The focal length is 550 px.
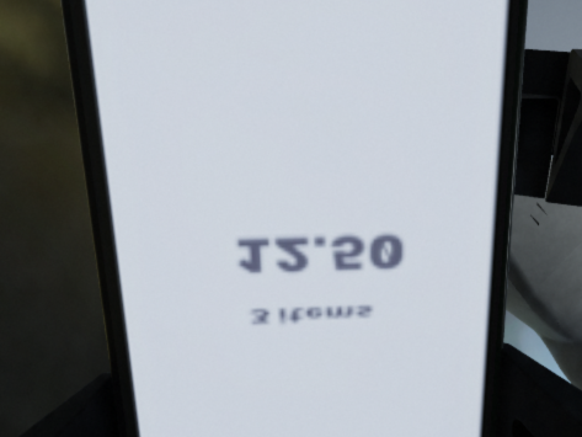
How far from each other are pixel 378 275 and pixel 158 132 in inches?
1.81

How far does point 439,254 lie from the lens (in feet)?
0.321

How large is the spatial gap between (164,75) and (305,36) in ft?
0.079

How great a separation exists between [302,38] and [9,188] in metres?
0.186

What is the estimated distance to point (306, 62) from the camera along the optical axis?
0.091m

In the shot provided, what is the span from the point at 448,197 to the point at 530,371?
0.033 meters

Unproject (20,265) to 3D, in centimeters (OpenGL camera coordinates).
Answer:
(-10.9, -1.9, -22.6)

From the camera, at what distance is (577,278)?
368 mm

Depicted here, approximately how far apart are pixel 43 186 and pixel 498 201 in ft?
0.699

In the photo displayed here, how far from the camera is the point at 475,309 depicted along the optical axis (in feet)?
0.328

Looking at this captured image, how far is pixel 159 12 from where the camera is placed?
0.294 ft

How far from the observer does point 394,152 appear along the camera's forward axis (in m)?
0.094

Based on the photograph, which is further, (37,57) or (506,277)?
(37,57)

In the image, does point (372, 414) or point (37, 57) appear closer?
point (372, 414)

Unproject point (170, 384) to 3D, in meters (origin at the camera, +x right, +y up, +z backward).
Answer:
(-0.023, -0.032, -0.105)

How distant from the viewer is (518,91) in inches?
3.58

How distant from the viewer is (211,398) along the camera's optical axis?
0.346 feet

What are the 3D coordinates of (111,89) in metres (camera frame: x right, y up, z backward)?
(-0.029, 0.021, -0.093)

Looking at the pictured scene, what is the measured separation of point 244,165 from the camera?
0.095 m
